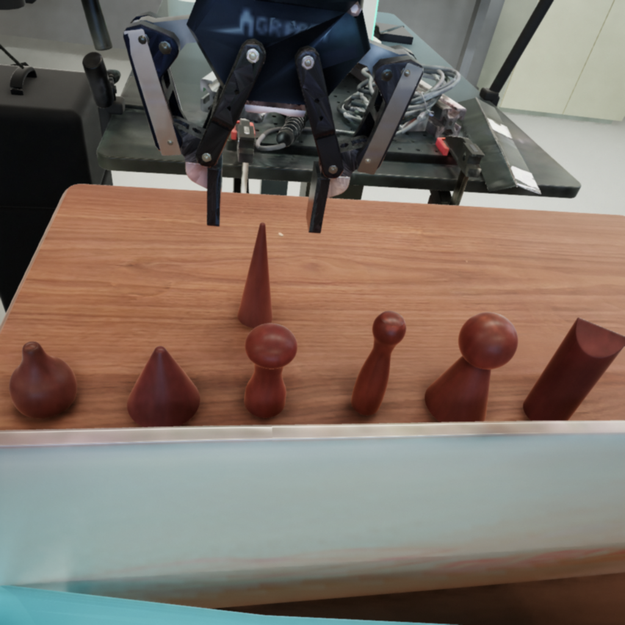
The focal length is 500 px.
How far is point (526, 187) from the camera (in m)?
0.590
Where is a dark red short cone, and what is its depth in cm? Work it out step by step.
Pixel: (166, 403)
Edges: (138, 378), (196, 411)
Apparent span = √((196 − 138)² + (411 − 378)²) = 67 px
True span ≈ 3.8 cm
Distance = focal length × true span / apparent span = 500 × 3.8 / 67 = 28.4 cm
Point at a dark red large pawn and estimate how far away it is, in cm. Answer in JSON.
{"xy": [471, 380], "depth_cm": 28.6}
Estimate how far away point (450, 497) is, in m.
0.135
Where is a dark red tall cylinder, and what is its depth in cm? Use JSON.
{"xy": [570, 379], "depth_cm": 28.4}
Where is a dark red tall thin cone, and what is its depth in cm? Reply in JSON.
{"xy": [257, 277], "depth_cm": 32.3}
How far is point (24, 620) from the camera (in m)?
0.197
